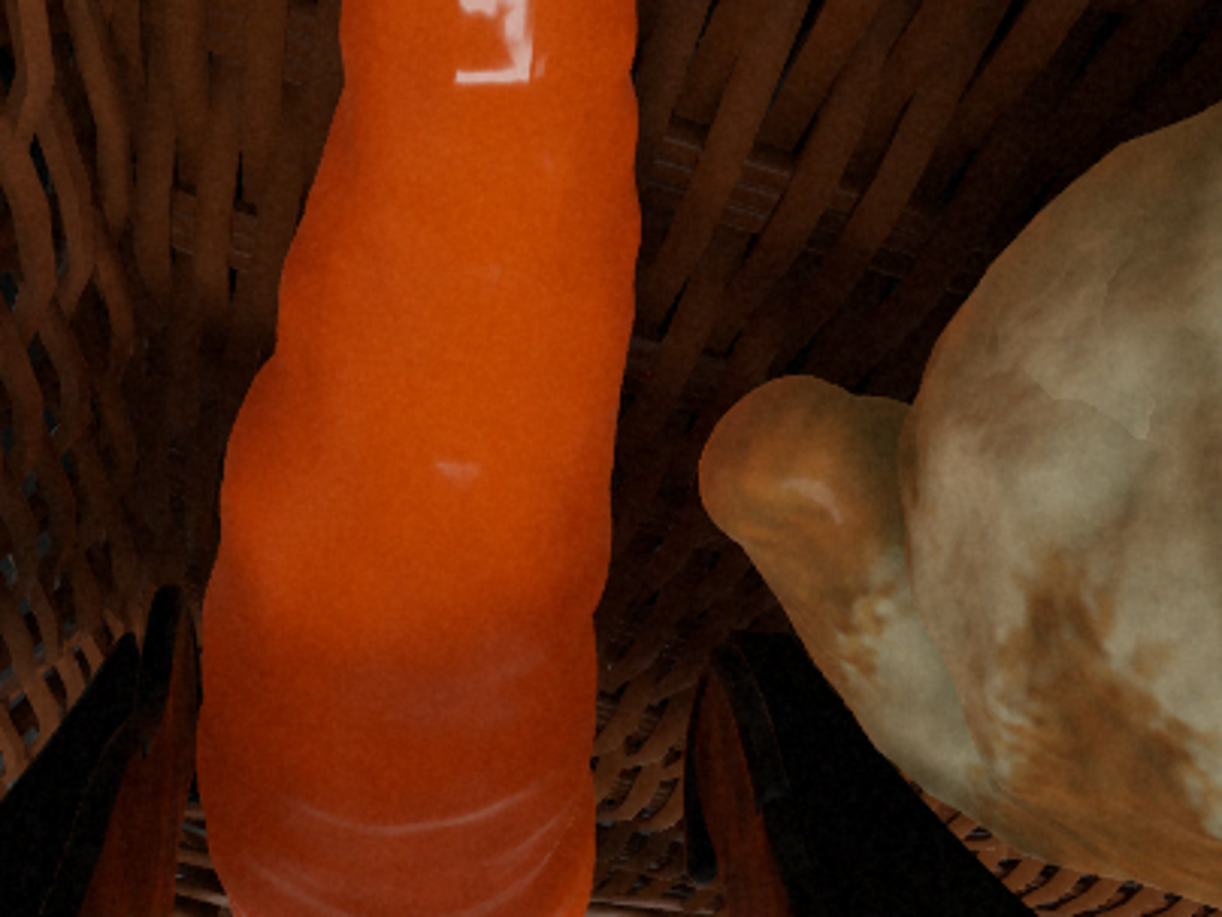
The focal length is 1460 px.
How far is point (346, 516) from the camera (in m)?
0.095
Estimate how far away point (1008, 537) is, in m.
0.072
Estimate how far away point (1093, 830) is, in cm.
7.6
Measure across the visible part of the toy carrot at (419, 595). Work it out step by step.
Real size ≈ 2.9 cm
Endpoints: (211, 576), (592, 612)
Apparent size = √((592 − 211)² + (612 − 576)²) = 383 px
